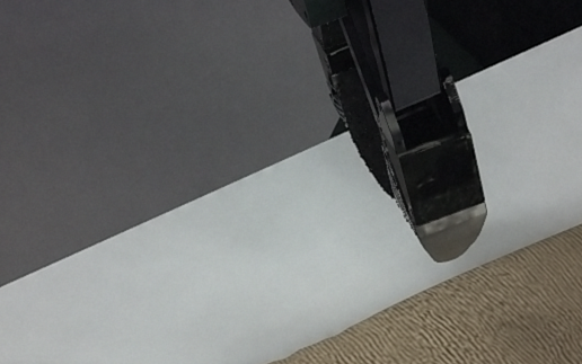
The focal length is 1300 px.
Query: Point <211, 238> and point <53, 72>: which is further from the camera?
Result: Point <53, 72>
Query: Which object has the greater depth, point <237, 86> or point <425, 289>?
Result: Point <237, 86>
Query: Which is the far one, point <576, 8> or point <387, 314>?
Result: Point <576, 8>
